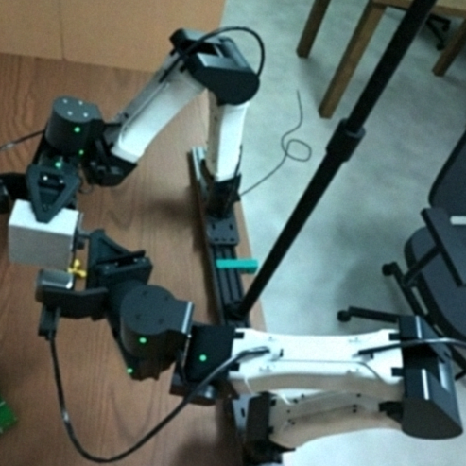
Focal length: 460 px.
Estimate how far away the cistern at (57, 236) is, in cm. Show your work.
True size ~ 9.7 cm
Edge pixels: (8, 229), (85, 241)
Size in pixels = sqrt((85 - 8)**2 + (241 - 229)**2) = 78 px
Distance = focal length * true size / size in pixels = 460 * 9.7 / 78 = 57.2 cm
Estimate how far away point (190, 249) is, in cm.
102.8
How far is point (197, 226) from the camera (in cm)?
106.9
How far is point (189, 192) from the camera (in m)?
1.123
